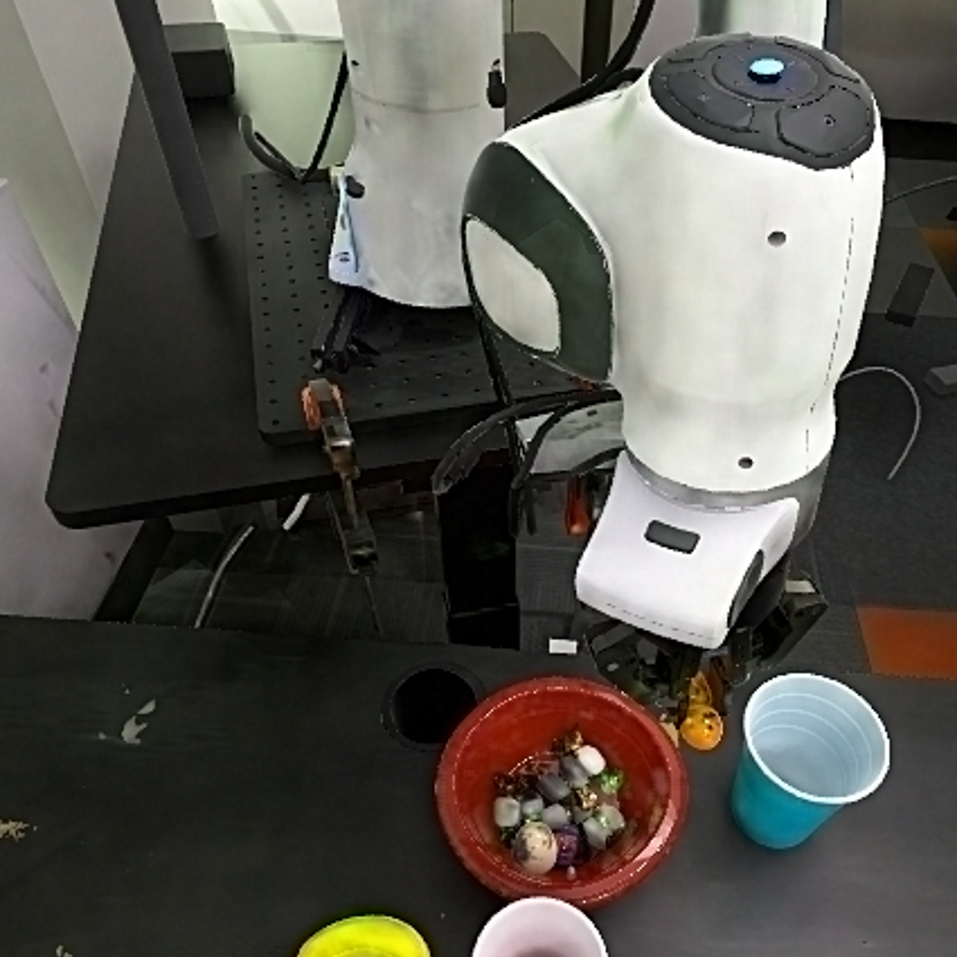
depth reading for the red bowl located at (469, 829) ... 0.540 m.
farthest of the blue cup located at (811, 744) and the banana ... The blue cup.
the blue cup located at (811, 744) breadth ... 0.124 m.
range the banana located at (363, 935) to the red bowl located at (469, 829) ... 0.093 m.
